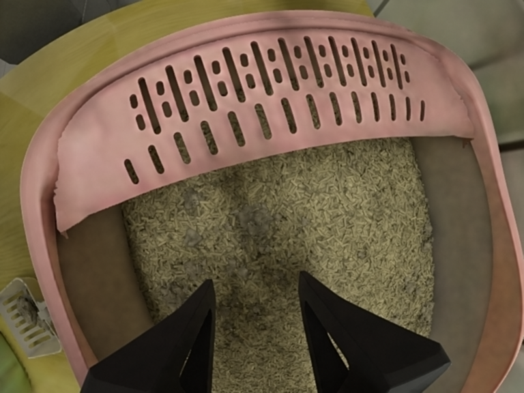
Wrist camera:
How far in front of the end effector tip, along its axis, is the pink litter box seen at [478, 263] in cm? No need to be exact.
1cm.
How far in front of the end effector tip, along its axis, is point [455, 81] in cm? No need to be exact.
3cm.
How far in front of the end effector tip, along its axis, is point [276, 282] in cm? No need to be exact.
6cm.
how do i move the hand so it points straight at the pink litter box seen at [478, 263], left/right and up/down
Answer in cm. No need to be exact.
20cm right and 3cm down.
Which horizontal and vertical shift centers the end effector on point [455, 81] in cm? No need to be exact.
13cm right and 11cm up.
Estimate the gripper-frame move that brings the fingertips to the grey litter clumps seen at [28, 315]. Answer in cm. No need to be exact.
28cm left, 11cm down and 2cm forward.
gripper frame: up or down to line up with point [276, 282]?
Down.
